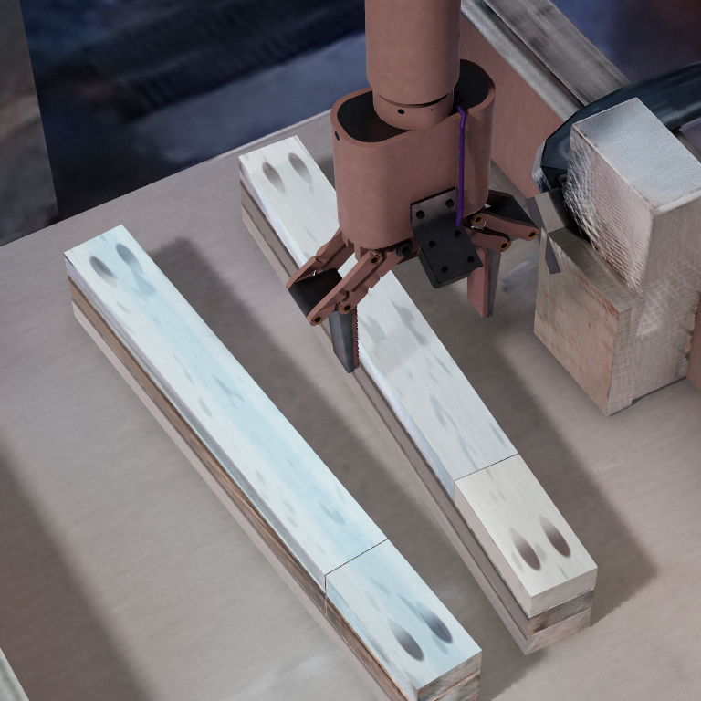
I'd like the distance from the camera to the surface at (396, 262).
114.5 cm

Depth-wise, which is further back, the pale blue offcut at (414, 660) or the surface at (560, 319)?
the surface at (560, 319)

please estimate depth for the wooden block at (636, 295)
122.1 cm

How long would a straight line from the wooden block at (636, 295) to the surface at (611, 659) be?
21.4 cm

Depth reading at the pale blue wooden strip at (306, 528)?
117.0 cm

depth from camera for the surface at (463, 109)
107.3 cm

Find the depth of the surface at (190, 550).
123.6 cm

Which is nearest the camera out of the surface at (409, 90) and the surface at (88, 320)?
the surface at (409, 90)

